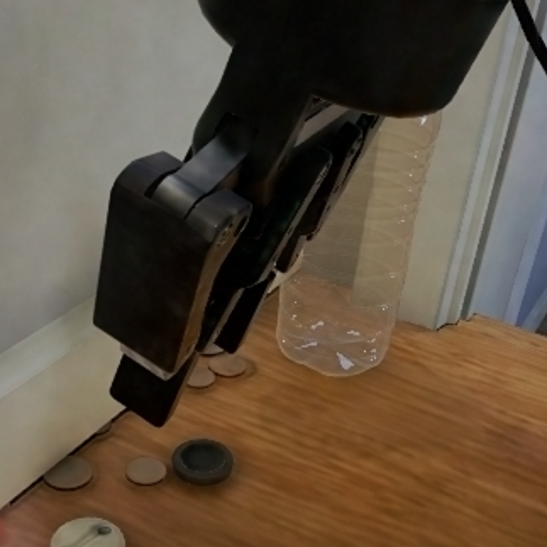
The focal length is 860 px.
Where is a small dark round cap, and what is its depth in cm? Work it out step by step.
Location: (193, 468)
Edges: (171, 462), (233, 462)
Size in the image = 233 − 171 = 62 px
Actual size ≈ 2.7 cm
Distance = focal length × actual size ÷ size in the image = 860 × 2.7 ÷ 62 = 37.5 cm
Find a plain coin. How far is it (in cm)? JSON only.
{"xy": [60, 475], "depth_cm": 36.5}
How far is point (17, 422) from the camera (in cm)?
33.6
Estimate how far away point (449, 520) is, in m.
0.366
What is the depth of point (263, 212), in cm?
23.0
